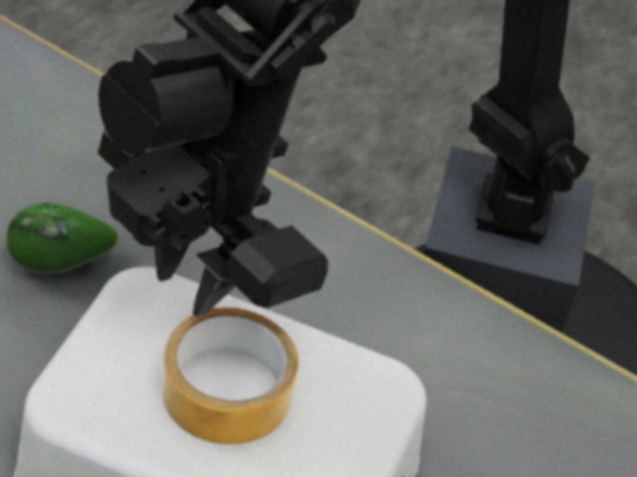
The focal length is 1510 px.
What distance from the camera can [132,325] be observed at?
3.695 feet

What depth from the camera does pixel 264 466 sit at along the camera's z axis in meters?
1.053

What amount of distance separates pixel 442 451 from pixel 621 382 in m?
0.178

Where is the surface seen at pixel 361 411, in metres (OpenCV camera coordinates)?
(0.031, 0.126, 1.097)

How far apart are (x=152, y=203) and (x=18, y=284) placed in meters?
0.338

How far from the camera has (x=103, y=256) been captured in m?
1.294

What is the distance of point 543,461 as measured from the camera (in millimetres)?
1198

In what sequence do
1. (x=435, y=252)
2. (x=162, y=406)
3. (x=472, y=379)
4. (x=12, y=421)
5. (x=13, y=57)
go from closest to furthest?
1. (x=162, y=406)
2. (x=12, y=421)
3. (x=472, y=379)
4. (x=435, y=252)
5. (x=13, y=57)

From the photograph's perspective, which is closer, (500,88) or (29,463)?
(29,463)

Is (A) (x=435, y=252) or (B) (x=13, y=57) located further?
(B) (x=13, y=57)

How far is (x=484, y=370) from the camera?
1.256 m

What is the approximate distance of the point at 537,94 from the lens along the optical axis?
1.227 meters

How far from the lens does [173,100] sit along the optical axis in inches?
35.46

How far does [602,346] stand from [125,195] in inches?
46.88

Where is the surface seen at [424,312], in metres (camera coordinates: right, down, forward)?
(0.091, 0.064, 1.292)

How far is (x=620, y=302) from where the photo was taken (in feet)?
6.852

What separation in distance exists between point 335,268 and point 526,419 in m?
0.216

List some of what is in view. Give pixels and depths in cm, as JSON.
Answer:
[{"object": "green avocado", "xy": [31, 243], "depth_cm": 123.1}]
